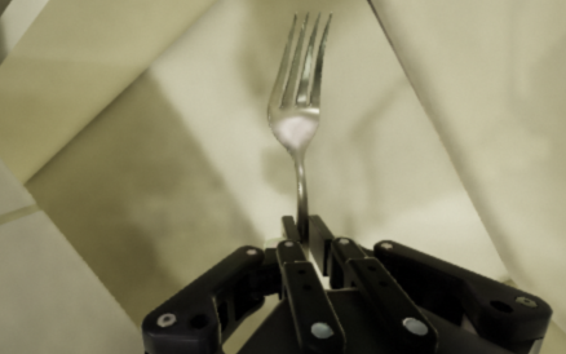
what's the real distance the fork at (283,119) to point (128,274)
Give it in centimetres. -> approx 25.0 centimetres
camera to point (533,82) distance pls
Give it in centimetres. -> The camera is 9.3 centimetres from point (533,82).
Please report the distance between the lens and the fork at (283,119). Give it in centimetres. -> About 14.8 centimetres.
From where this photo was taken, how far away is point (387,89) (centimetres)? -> I'd estimate 18.9 centimetres.
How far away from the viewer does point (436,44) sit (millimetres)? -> 143 millimetres.
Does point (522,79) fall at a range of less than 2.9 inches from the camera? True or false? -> false
